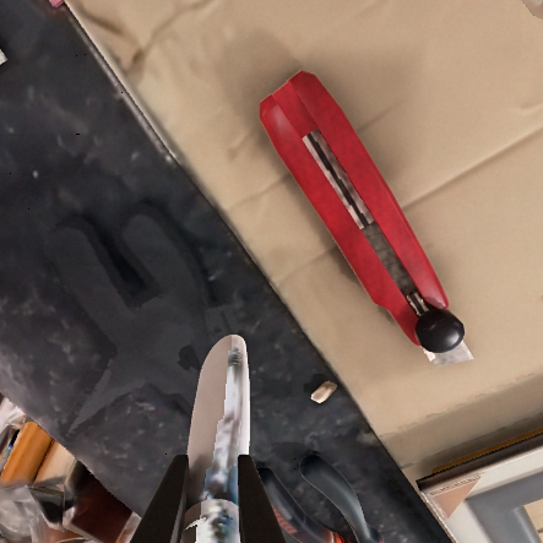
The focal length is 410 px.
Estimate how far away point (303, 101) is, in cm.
15.3
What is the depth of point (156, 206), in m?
0.190
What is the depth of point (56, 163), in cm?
18.1
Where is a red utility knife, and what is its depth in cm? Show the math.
Location: (358, 232)
Opposite edges: (338, 245), (399, 206)
Size in the image = √((399 − 338)² + (245 − 206)²) = 72 px
Physical size ≈ 3.0 cm
Distance from the camera = focal length × physical size ÷ size in the image = 410 × 3.0 ÷ 72 = 17.1 cm
